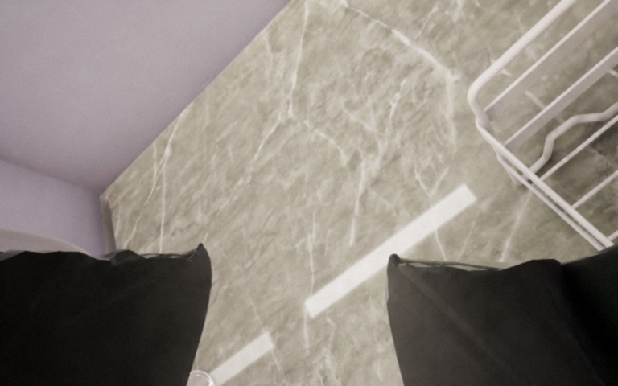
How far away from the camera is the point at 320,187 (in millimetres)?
448

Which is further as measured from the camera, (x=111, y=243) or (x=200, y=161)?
(x=111, y=243)

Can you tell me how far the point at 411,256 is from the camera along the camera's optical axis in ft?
1.213

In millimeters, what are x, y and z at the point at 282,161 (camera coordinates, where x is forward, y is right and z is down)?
(491, -29, -35)

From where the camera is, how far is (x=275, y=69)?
0.549 m

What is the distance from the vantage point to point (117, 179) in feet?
2.229

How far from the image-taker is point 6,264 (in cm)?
4.0

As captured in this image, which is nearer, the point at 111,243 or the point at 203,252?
the point at 203,252

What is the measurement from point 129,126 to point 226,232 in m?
0.246

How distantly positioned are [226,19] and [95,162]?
286mm

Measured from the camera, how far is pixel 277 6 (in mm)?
579

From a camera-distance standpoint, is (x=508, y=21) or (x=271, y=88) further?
(x=271, y=88)

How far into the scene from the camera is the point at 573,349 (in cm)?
3.6

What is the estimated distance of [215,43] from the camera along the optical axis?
0.585 meters

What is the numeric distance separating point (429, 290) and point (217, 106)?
1.818 ft

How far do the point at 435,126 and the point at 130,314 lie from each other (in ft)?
1.200

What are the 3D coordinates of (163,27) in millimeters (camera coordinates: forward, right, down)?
(545, -178, -203)
